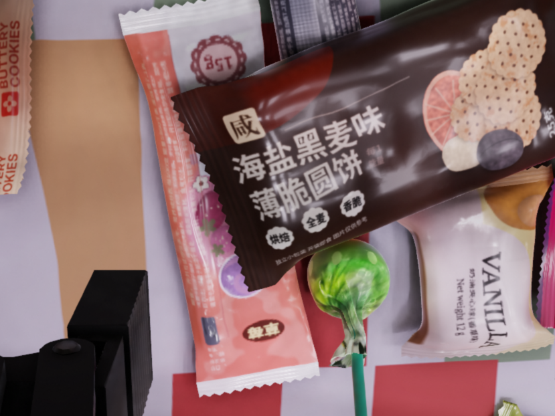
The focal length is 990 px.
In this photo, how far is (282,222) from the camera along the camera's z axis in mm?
273

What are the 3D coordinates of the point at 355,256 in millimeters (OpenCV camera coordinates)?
(23, 15, 297)

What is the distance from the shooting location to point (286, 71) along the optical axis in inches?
10.42

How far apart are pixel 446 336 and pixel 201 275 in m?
0.077

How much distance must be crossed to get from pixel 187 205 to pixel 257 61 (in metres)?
0.048

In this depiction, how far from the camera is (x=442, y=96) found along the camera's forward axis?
0.908ft

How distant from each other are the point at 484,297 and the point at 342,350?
4.7 centimetres

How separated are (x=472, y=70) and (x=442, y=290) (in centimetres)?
6.7

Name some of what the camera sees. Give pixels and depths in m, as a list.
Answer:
- dark brown cracker packet (389, 110): 0.274 m

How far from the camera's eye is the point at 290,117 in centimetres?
26.6

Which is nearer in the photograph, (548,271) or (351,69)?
(351,69)

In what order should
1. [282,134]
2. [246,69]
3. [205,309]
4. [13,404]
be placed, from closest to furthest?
1. [13,404]
2. [282,134]
3. [246,69]
4. [205,309]

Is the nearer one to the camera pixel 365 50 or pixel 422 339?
pixel 365 50

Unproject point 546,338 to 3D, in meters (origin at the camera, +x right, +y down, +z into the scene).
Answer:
(0.086, 0.042, 0.315)

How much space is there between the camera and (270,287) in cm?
30.6

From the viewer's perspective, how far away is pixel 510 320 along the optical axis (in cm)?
29.8

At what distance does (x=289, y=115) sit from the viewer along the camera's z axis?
26.6 cm

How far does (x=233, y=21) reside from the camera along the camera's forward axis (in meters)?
0.286
